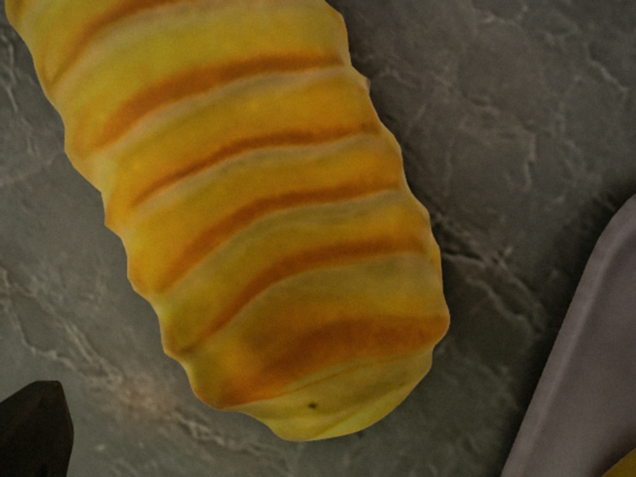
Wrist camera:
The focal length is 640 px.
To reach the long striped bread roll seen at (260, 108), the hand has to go left.
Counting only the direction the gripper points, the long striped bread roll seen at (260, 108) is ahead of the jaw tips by four centimetres.
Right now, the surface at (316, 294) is three centimetres from the gripper tips.
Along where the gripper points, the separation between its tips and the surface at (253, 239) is three centimetres.
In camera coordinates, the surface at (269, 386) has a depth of twelve centimetres.
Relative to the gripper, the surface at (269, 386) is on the left.
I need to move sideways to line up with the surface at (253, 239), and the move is two centimetres to the left.
